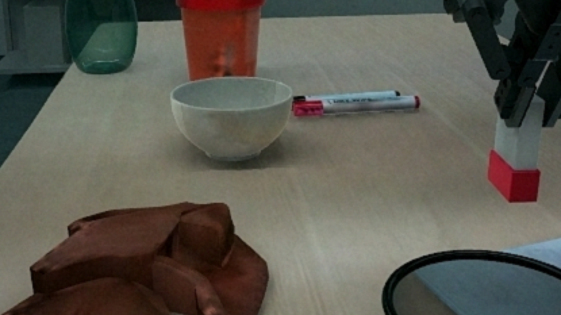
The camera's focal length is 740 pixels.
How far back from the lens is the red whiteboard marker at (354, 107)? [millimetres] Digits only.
829
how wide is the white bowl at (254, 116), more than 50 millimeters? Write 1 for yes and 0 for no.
1
